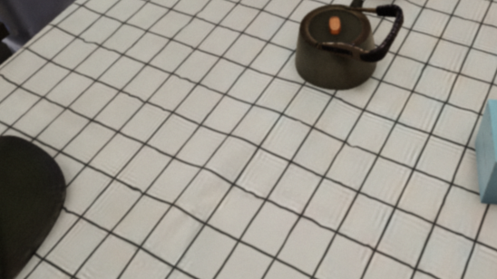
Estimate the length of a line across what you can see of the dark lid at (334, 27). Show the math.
Actual span ≈ 6.0 cm
Edge pixels: (308, 27), (361, 27)
Span in the image = 361 - 308 = 53 px
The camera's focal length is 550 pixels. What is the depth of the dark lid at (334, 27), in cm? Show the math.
Depth = focal length × actual span / span in the image = 550 × 6.0 / 53 = 62.3 cm
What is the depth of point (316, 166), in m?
0.557
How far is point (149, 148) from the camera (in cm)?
58.1
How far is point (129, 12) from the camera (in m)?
0.739
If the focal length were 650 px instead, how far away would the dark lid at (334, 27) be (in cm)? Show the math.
Depth = focal length × actual span / span in the image = 650 × 6.0 / 53 = 73.6 cm
